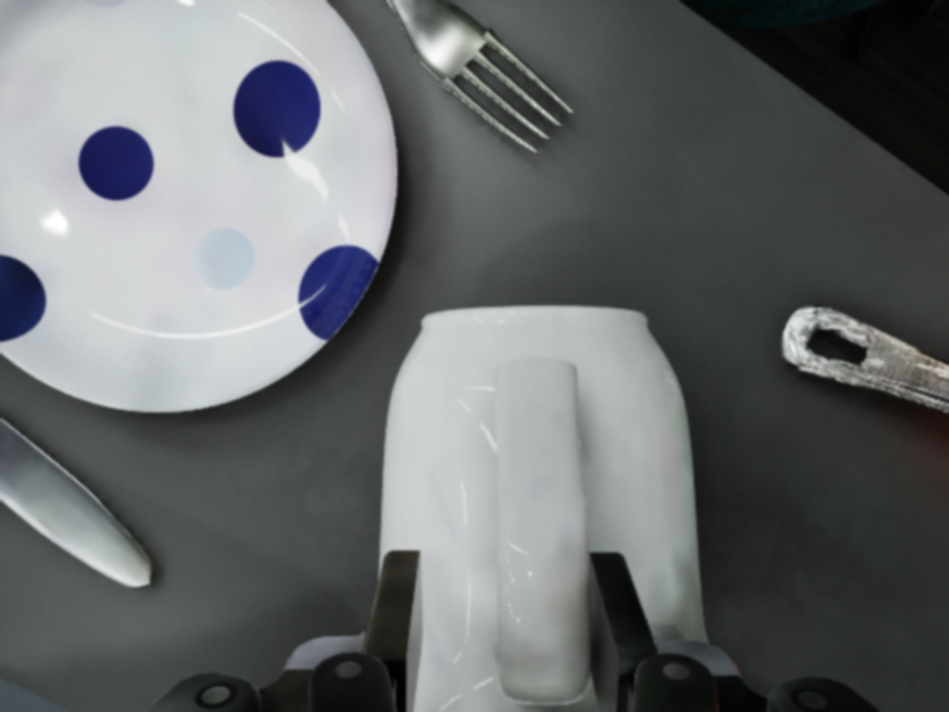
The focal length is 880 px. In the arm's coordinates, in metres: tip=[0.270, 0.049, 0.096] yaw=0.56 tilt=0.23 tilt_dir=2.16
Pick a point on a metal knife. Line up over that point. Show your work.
Metal knife: pixel (49, 482)
Where the gripper would land: (499, 569)
Error right in the picture ≈ -0.139 m
Error up in the picture ≈ 0.004 m
Picture right, in the arm's axes = (cos(yaw), sin(yaw)) = (cos(0.56), sin(0.56)) = (0.847, 0.531)
Picture up, in the arm's axes = (-sin(yaw), cos(yaw)) = (-0.531, 0.847)
Move = error right · picture right + error up · picture up = -0.139 · (0.847, 0.531) + 0.004 · (-0.531, 0.847) = (-0.120, -0.070) m
New position = tip + move = (0.270, 0.049) + (-0.120, -0.070) = (0.150, -0.021) m
Length of the move = √((-0.120)² + (-0.070)²) = 0.139 m
Lined up to begin with (within 0.02 m)? 0.139 ≥ 0.02, so no
